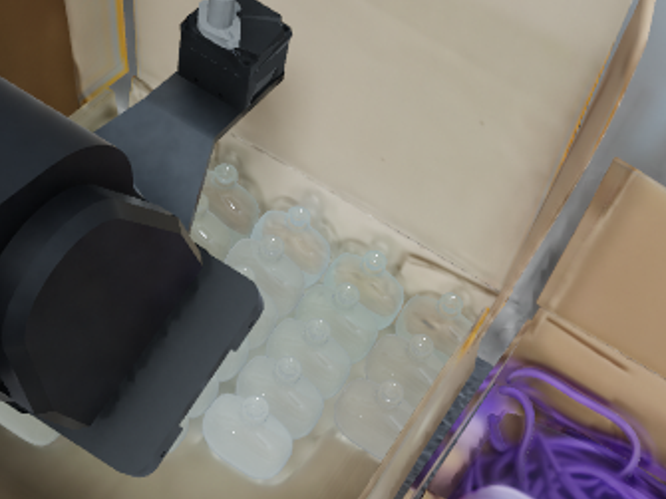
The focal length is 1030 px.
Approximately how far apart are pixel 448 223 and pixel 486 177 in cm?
4.7

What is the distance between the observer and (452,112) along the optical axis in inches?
15.40

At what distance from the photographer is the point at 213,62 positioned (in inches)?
12.34

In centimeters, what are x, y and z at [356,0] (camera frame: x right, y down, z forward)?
(0.9, -9.0, 37.5)

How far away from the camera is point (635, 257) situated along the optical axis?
391mm

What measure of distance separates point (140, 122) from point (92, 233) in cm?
11.0

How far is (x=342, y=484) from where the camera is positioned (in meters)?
0.46

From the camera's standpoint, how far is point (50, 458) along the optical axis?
0.44 meters

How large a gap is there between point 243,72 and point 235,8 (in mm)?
19

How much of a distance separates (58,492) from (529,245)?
0.22 m

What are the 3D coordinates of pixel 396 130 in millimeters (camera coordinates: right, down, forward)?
(26, -49, 421)

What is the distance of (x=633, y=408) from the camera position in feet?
1.52

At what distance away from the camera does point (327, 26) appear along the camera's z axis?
1.300ft

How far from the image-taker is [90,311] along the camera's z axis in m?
0.23

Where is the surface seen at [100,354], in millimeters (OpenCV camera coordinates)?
(-55, 25, 251)

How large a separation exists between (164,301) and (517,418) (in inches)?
9.45

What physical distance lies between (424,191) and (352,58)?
0.237ft

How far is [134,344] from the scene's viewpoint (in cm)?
26.9
